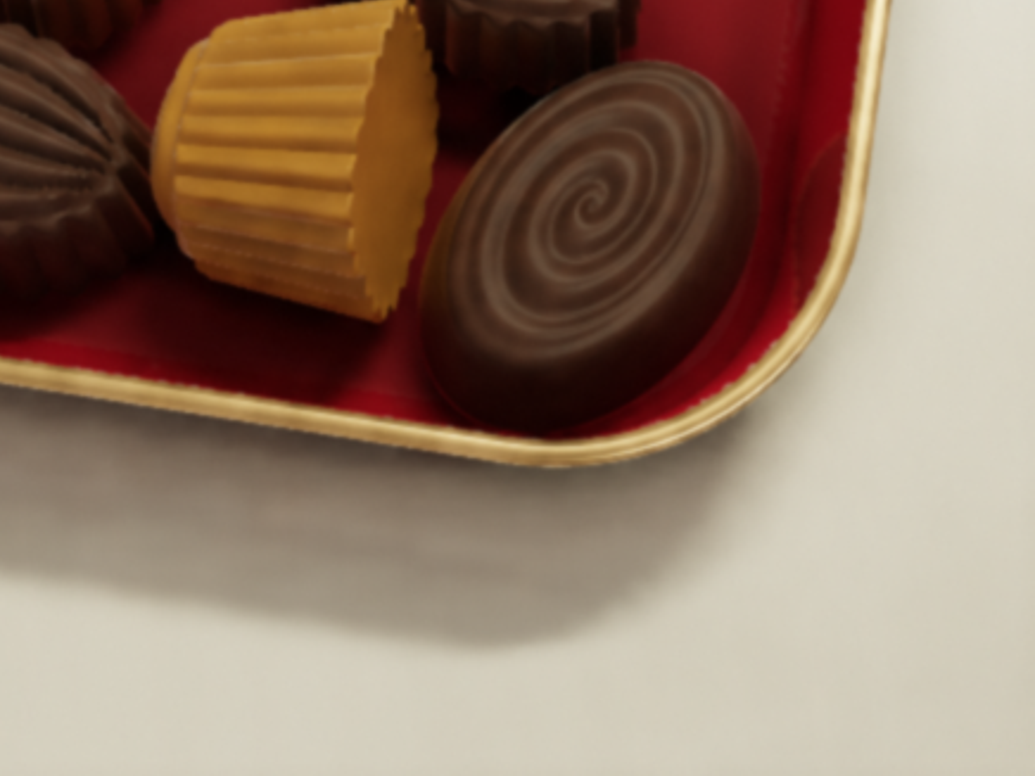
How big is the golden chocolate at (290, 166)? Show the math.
True size ≈ 2.9 cm
Edge pixels: (258, 291), (333, 4)
Size in the image = √((333 - 258)² + (291 - 4)²) = 297 px
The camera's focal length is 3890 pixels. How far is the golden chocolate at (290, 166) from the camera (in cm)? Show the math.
Depth = focal length × true size / size in the image = 3890 × 2.9 / 297 = 38.0 cm
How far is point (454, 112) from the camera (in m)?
0.394
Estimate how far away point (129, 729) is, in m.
0.377
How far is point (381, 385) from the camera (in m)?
0.384
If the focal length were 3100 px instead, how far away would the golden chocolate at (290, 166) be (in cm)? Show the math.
Depth = focal length × true size / size in the image = 3100 × 2.9 / 297 = 30.3 cm
